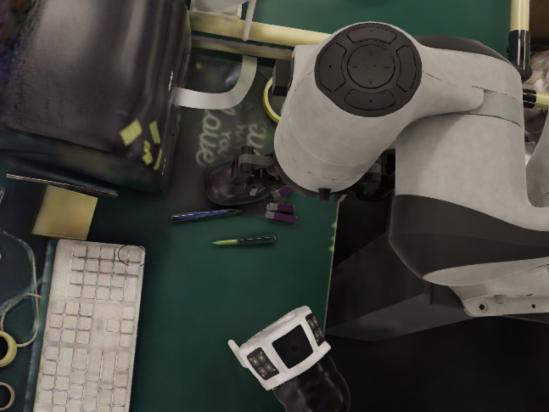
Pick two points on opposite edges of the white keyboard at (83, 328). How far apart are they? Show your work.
Real size: about 12.0 cm
Edge pixels: (46, 324), (136, 334)
Size in pixels = sqrt((136 - 46)^2 + (334 - 324)^2) = 91 px
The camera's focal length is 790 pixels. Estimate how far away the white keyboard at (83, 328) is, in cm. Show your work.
Distance from the camera = focal length * real size / size in pixels = 790 * 12.0 / 91 = 104.2 cm
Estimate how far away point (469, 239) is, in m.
0.53
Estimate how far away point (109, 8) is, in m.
1.01
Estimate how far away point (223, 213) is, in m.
1.13
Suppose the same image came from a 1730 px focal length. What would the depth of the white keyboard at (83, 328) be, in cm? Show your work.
Distance from the camera = focal length * real size / size in pixels = 1730 * 12.0 / 91 = 228.1 cm
